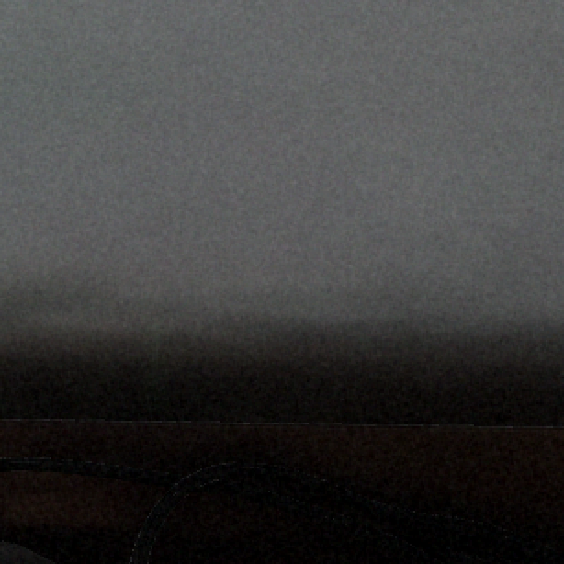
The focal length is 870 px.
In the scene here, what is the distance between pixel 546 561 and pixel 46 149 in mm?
146

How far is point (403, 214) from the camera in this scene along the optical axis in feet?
0.670

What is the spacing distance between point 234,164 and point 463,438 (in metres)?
0.083

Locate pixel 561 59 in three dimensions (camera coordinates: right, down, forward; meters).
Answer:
(0.052, -0.041, 0.170)

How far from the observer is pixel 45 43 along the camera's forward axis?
0.540 ft

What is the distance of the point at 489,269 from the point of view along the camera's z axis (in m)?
0.221

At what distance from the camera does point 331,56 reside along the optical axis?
16.8 cm

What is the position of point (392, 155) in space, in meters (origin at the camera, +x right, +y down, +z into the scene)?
(0.023, -0.026, 0.189)

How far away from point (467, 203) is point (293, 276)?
0.047m

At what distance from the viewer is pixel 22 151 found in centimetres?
18.6

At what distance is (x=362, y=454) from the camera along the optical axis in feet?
0.665

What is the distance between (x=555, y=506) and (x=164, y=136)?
12.4cm

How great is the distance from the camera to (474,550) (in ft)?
0.674

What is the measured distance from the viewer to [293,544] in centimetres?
20.3

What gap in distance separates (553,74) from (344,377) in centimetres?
11.8

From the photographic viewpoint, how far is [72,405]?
0.904 ft

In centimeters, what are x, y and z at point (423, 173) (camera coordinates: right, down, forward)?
(3.1, -2.3, 19.4)
